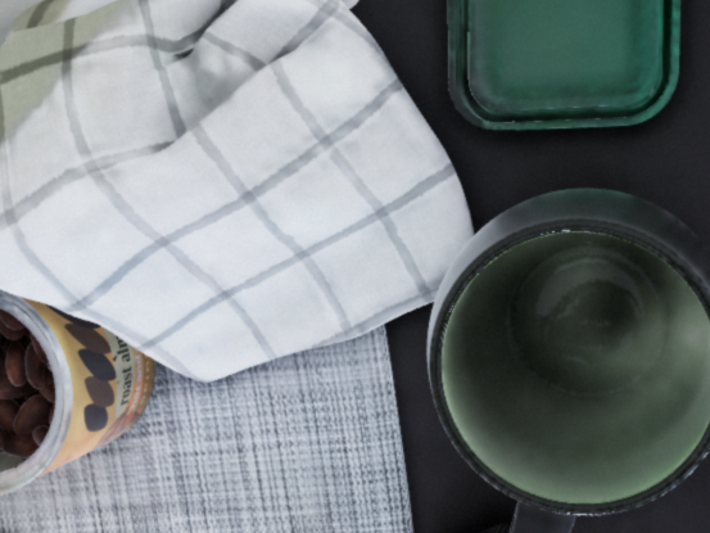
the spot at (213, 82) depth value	33.1 centimetres
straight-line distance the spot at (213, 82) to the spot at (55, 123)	5.6 centimetres
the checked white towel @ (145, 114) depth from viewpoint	32.0 centimetres
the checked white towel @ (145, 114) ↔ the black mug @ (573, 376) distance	19.0 centimetres
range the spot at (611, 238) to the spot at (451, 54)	9.7 centimetres
